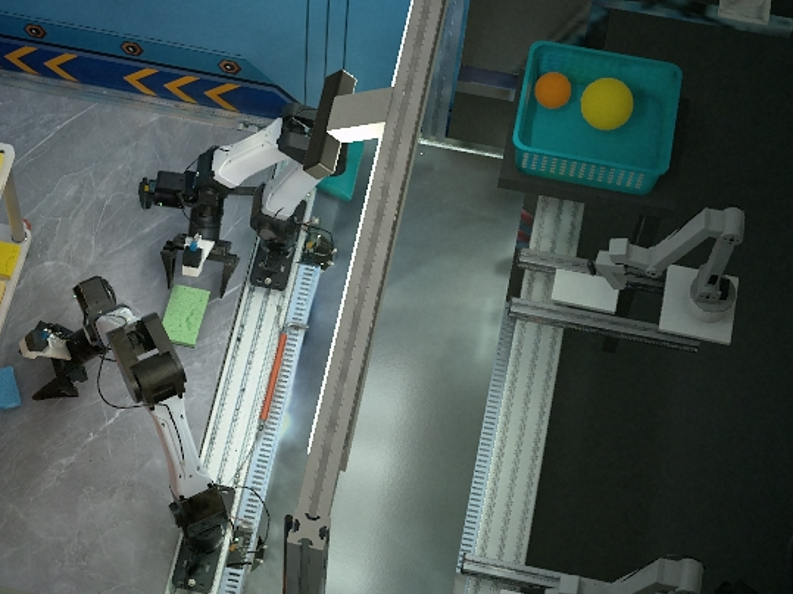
Operator: How much jaw opening does the yellow ball seen at (608, 105) require, in m? Tell me briefly.
Robot: The yellow ball seen at (608, 105): about 0.09m.
Operator: What's the as-the-crow-flies distance from the red rod seen at (265, 405) to the yellow ball seen at (608, 105), in m? Tell me briefly.
Robot: Best guess: 0.87m.
